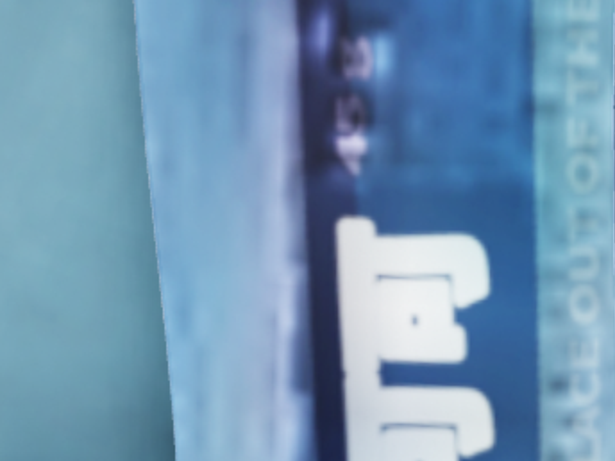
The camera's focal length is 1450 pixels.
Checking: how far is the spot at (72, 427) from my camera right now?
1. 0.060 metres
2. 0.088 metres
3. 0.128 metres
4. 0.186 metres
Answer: 4
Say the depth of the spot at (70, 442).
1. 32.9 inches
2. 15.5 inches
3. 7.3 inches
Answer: 3
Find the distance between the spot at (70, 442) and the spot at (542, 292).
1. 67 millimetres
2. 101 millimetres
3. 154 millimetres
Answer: 1
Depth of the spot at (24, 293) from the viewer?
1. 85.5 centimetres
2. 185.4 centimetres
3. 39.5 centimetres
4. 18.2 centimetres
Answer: 4
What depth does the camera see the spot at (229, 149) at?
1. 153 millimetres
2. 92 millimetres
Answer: 1
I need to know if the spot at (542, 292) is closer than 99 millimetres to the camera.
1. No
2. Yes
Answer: 1
